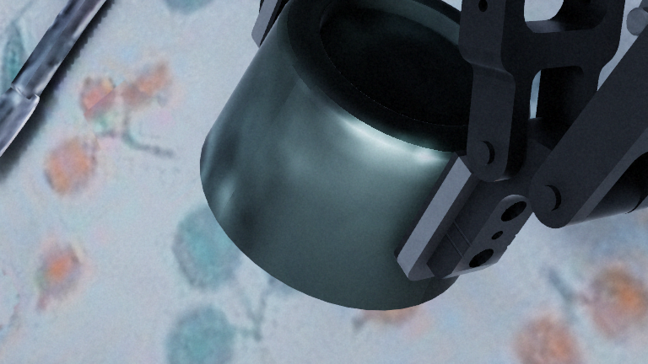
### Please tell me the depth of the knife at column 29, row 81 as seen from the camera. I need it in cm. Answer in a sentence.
That's 46.6 centimeters.

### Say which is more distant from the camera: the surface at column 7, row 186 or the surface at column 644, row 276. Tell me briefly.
the surface at column 7, row 186

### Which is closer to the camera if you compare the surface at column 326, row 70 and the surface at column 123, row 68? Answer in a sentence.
I'd say the surface at column 326, row 70.

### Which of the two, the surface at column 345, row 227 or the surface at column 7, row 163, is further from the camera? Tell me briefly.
The surface at column 7, row 163, I'd say.

